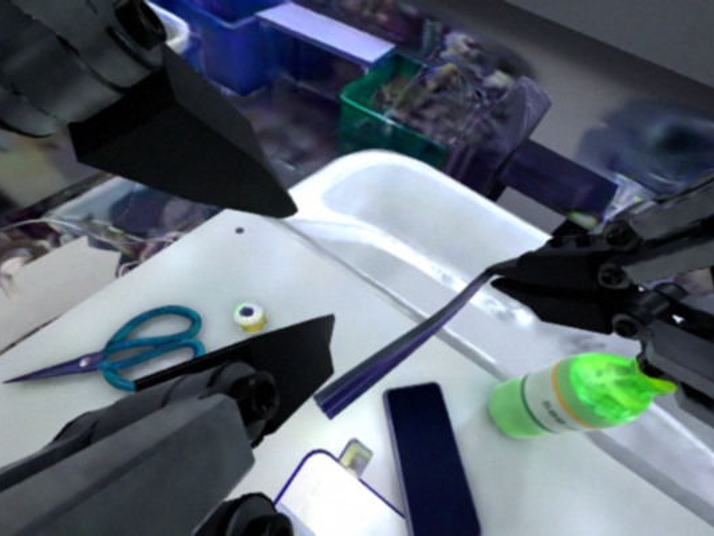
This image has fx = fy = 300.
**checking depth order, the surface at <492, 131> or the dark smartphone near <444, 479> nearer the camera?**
the dark smartphone near <444, 479>

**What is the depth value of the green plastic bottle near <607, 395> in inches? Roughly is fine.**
10 inches

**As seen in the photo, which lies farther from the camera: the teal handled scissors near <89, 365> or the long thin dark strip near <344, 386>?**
the teal handled scissors

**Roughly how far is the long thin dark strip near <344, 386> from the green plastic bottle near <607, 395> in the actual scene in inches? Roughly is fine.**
10 inches

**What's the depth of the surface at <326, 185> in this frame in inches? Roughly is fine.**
24 inches

